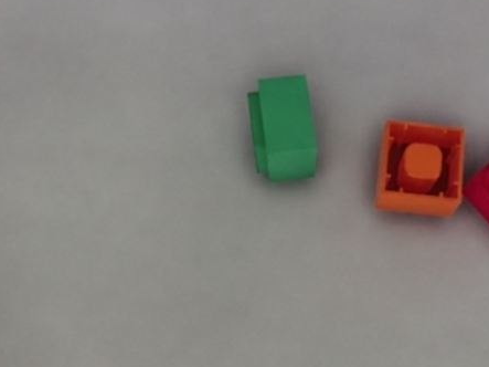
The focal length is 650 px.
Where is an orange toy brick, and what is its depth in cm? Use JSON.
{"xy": [404, 177], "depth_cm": 26.1}
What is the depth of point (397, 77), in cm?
29.3
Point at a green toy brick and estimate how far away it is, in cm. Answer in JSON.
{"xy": [290, 113], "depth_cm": 25.1}
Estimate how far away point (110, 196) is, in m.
0.273
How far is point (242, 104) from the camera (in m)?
0.286
